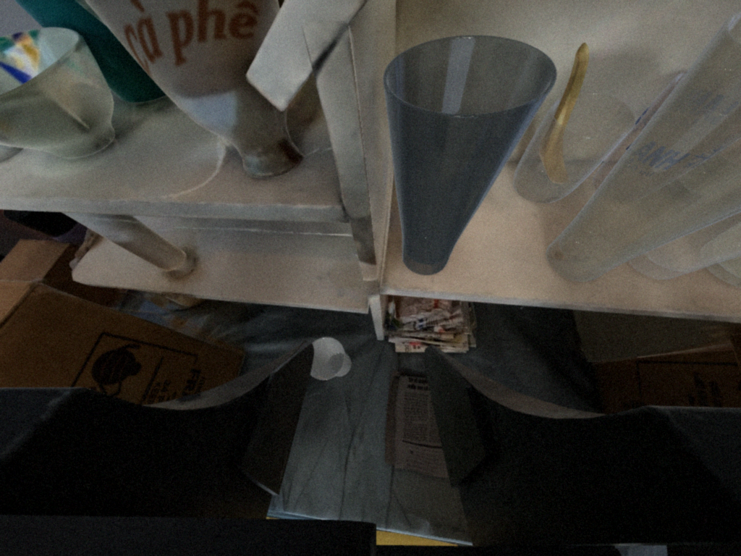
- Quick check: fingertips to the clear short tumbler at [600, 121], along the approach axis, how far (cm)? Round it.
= 21
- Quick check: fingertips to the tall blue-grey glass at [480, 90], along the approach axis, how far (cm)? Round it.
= 11
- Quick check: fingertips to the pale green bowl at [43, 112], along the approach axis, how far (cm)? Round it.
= 10
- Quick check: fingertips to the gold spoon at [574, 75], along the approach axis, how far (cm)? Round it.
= 17
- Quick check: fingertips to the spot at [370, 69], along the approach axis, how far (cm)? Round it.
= 6
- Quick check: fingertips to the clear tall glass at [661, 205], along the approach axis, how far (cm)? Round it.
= 6
